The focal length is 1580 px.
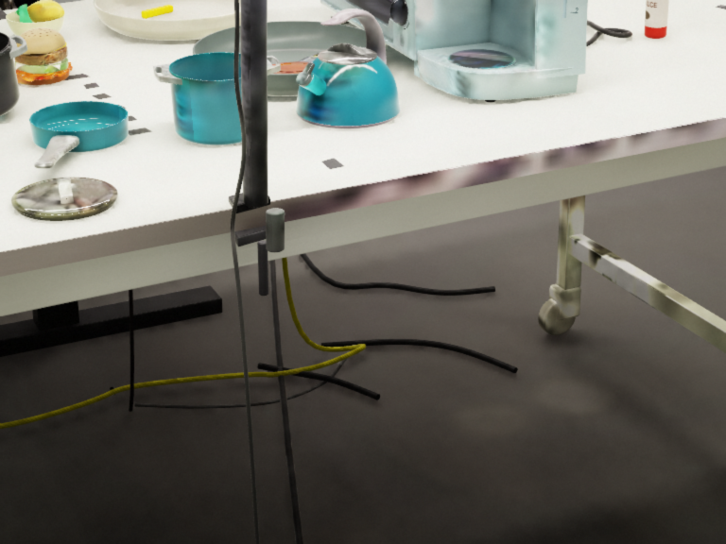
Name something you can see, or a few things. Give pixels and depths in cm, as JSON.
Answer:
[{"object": "pot lid", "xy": [74, 202], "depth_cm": 164.5}, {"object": "teal pan", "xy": [73, 121], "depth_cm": 189.9}, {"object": "sauce bottle", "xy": [659, 11], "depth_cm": 219.5}, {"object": "teal kettle", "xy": [334, 104], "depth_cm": 186.9}]

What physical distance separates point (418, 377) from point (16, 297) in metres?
1.42

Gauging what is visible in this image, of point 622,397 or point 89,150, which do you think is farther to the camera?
point 622,397

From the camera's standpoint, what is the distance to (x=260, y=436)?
2.74 metres

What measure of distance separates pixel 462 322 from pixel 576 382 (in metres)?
0.32

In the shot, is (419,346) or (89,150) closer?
(89,150)

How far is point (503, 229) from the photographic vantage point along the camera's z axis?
140.47 inches

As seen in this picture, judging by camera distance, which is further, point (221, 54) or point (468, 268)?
point (468, 268)

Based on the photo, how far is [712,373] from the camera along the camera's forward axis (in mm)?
2931

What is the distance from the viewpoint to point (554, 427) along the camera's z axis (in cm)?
275.6

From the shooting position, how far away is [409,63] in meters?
2.12

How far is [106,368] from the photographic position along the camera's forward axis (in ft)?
9.76

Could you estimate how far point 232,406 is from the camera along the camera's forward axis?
283.2 centimetres

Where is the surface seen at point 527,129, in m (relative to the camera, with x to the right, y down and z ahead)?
(0.194, -0.168, 1.869)

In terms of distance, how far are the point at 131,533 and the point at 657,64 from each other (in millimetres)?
1079

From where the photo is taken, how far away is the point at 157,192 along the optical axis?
169.7 centimetres

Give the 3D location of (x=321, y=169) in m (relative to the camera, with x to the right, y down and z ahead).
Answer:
(-0.046, -0.114, 1.755)

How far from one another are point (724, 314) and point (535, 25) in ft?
4.54
